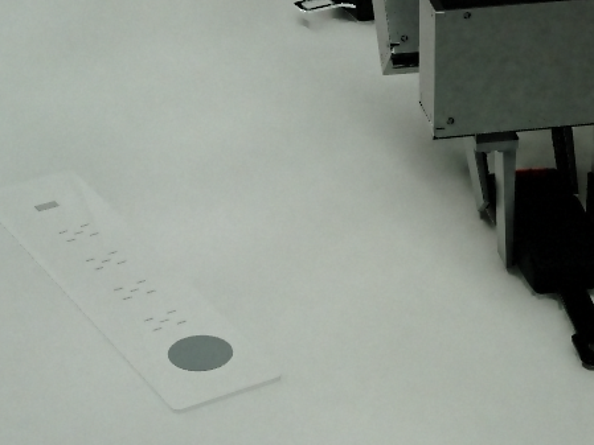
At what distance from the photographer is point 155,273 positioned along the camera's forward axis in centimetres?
132.8

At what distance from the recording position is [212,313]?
50.60 inches

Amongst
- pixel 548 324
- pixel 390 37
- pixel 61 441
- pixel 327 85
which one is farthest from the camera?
pixel 327 85

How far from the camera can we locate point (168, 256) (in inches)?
53.24

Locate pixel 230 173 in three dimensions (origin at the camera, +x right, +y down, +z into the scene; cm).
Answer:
(-4.6, -3.4, 144.9)

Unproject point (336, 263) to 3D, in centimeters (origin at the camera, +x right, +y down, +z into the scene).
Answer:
(2.6, 2.6, 134.1)

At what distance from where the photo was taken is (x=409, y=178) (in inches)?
56.64

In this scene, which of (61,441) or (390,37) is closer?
(61,441)

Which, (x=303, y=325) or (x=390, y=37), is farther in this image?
(x=390, y=37)

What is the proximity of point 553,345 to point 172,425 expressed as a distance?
0.239 meters

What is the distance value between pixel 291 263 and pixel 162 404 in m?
0.174

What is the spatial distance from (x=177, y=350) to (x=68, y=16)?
510mm

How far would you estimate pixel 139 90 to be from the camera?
156.5 cm

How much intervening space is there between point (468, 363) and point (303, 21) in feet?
1.657

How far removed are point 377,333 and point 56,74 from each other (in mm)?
436

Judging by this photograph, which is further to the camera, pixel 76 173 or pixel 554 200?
pixel 76 173

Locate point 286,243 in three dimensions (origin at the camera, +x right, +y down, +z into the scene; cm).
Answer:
(-0.7, 1.4, 136.5)

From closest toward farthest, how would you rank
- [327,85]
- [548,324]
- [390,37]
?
[548,324] < [390,37] < [327,85]

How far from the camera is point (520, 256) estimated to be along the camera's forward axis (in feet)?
4.313

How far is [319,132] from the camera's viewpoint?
59.10 inches

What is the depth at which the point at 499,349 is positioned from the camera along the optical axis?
1251mm

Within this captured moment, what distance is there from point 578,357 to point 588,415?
6.0cm

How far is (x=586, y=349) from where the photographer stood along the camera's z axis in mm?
1236
